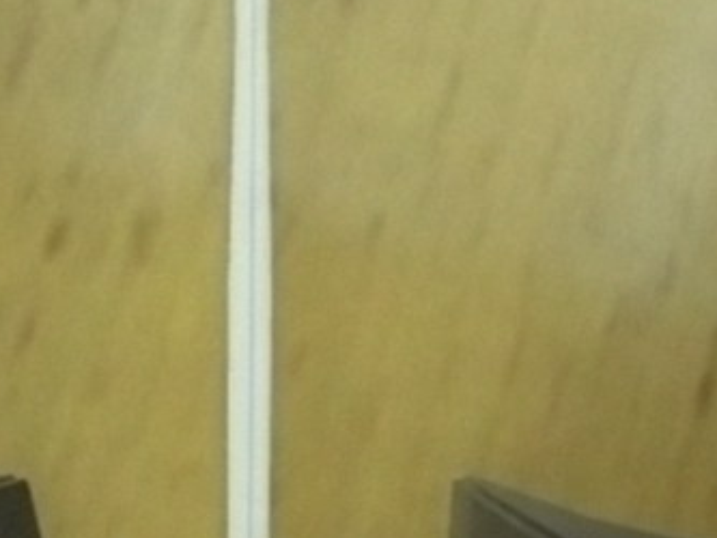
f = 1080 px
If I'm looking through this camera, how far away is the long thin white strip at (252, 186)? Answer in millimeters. 160 millimeters
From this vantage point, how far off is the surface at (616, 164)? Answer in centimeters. 16.7 centimeters
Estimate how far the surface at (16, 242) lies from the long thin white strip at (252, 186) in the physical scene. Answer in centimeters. 3.8 centimeters
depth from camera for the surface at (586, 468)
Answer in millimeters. 165 millimeters
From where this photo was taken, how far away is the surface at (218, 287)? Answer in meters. 0.165 meters
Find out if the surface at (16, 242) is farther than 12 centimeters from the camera Yep
